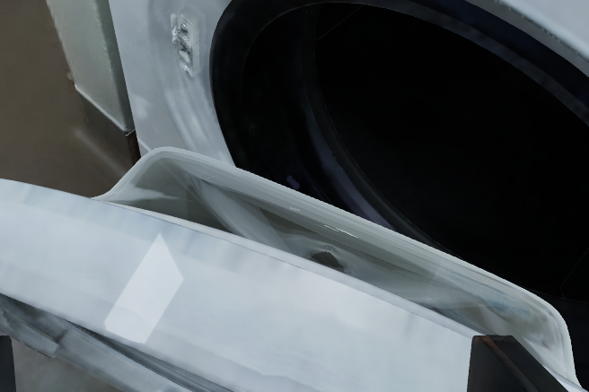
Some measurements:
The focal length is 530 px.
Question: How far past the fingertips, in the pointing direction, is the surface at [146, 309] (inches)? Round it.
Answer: Roughly 2 in.

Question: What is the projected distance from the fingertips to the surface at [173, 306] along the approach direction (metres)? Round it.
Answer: Approx. 0.05 m.

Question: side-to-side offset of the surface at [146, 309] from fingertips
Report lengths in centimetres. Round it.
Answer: Something like 3 cm to the left.

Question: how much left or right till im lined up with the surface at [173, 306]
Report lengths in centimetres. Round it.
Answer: Approximately 2 cm to the left.

